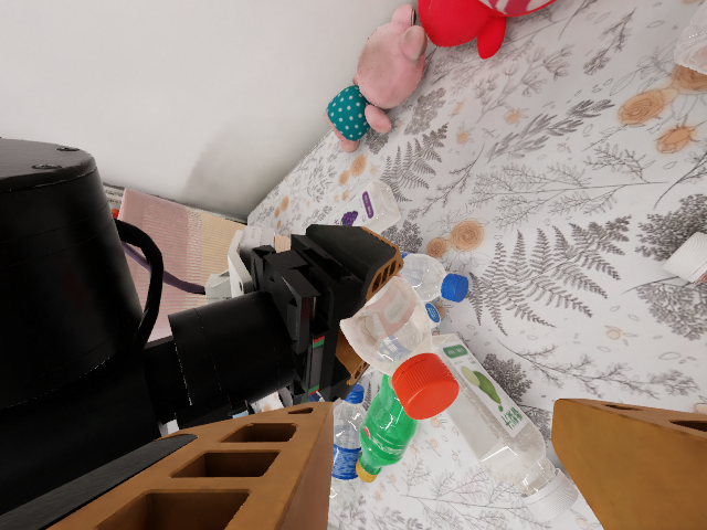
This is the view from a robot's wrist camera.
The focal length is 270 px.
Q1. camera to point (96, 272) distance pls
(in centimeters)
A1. 7.7 cm

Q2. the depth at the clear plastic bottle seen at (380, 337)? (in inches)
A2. 5.9 in

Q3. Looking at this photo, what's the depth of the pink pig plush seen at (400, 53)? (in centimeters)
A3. 35.3 cm

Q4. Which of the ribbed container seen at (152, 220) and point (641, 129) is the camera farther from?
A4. The ribbed container seen at (152, 220)

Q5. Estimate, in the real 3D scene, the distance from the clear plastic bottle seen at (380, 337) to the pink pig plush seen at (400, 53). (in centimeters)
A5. 38.2 cm

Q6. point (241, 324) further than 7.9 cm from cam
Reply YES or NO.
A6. YES

